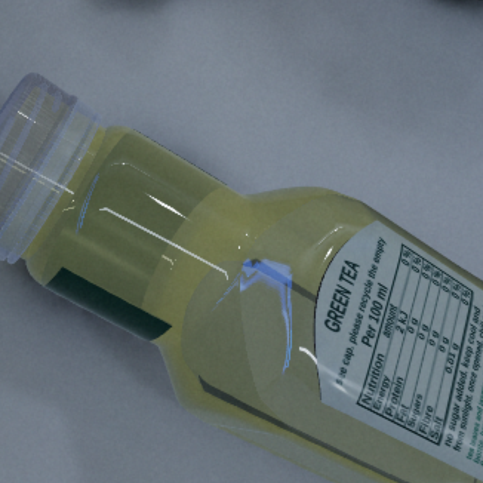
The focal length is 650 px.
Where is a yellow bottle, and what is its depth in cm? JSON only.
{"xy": [242, 295], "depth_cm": 13.6}
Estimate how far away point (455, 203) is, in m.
0.243
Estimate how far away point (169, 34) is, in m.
0.205
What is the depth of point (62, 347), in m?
0.167
